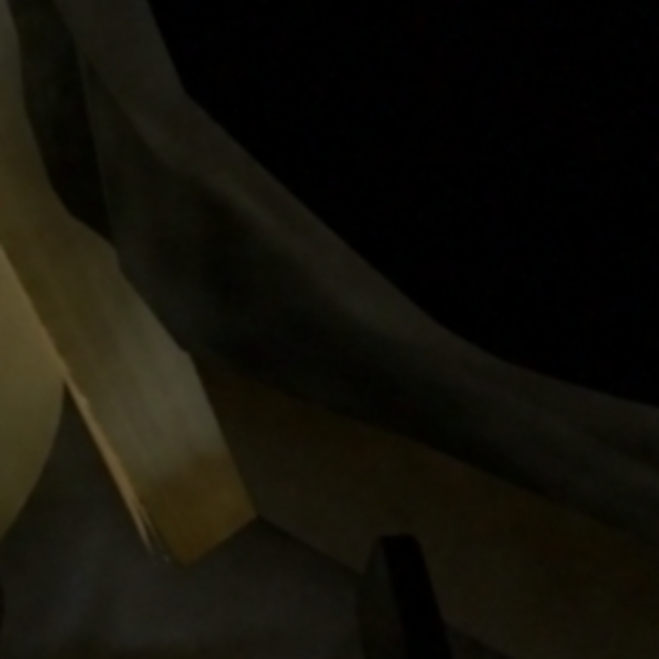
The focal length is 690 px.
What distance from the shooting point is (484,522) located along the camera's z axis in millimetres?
209

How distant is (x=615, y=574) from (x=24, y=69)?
0.195 m

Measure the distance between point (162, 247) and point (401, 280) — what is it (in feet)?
0.094

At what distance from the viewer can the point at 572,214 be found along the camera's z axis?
16.5 cm

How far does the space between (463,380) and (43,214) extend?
0.309 feet

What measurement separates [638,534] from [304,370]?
0.017 m

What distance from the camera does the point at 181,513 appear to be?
5.81 inches

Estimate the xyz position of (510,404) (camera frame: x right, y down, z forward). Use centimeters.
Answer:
(0.6, 0.3, 2.3)

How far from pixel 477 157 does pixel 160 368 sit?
0.100 metres

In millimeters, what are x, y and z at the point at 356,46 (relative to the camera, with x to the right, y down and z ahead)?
(4, -27, 64)

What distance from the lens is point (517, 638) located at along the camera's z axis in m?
0.219

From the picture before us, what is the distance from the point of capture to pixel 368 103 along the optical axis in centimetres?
6.4

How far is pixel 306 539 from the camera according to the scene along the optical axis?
27.1 centimetres

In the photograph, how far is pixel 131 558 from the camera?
26.1cm

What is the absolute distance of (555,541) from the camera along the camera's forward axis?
7.66 inches

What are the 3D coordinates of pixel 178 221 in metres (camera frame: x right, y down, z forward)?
(-0.007, -0.005, 0.029)

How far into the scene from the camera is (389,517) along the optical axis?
236 millimetres
